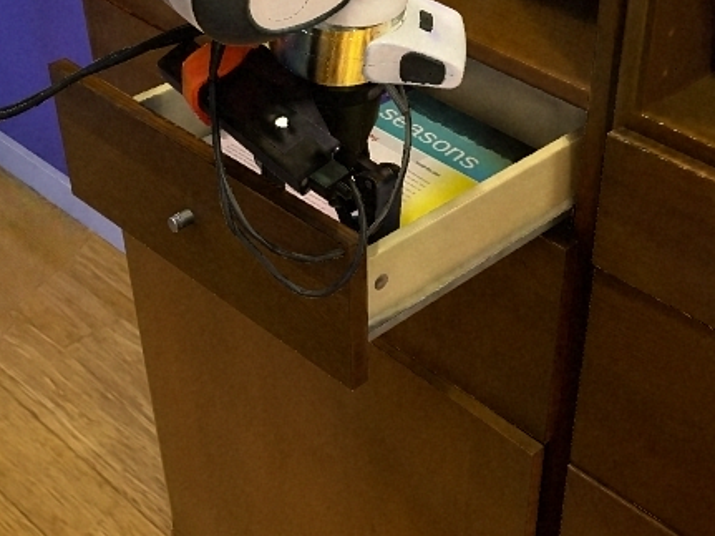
true distance the point at 121,470 to the point at 554,423 - 1.17 m
distance camera to the point at 113,428 - 2.17 m
the point at 521,526 depth estimate - 1.16 m
depth at the point at 415,409 - 1.22 m
Euclidean the point at 78,163–the point at 262,362 - 0.48 m
est. distance the point at 113,428 to the point at 521,526 - 1.17 m
the point at 121,470 distance to camera - 2.09 m
